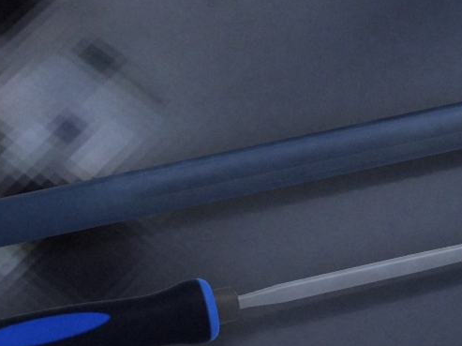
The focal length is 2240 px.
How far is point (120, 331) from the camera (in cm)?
61.3
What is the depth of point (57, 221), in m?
0.637
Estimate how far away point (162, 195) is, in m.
0.642
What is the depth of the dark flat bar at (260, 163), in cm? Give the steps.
True span: about 1.4 cm
Edge pixels: (256, 144), (266, 190)
Span in pixels = sqrt((266 - 256)^2 + (190 - 144)^2) = 47 px
Depth = focal length * true span / span in pixels = 2240 * 1.4 / 47 = 66.7 cm
